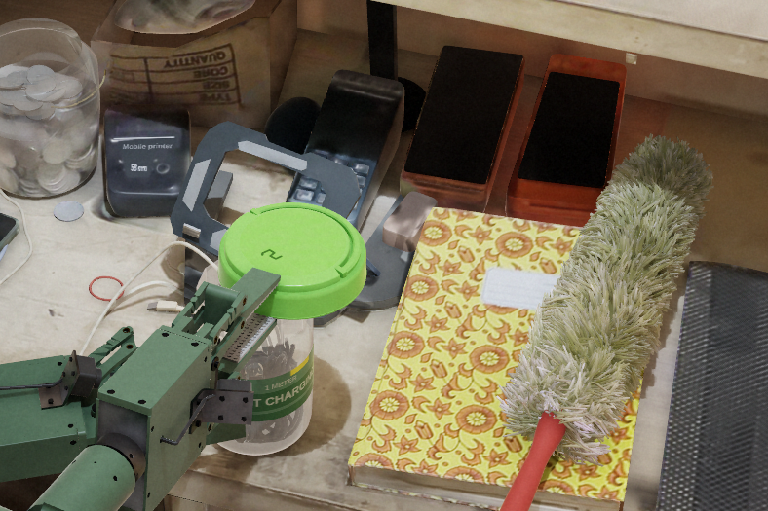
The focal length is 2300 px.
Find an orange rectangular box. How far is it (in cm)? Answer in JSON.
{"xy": [475, 118], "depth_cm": 212.1}
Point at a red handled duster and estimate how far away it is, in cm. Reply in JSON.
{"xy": [655, 217], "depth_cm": 194.2}
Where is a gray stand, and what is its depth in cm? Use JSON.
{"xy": [209, 234], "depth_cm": 197.7}
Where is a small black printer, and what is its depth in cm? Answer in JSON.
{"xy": [140, 165], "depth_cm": 208.3}
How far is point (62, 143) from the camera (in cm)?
205.7
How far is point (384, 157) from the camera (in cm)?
208.9
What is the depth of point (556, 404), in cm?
177.9
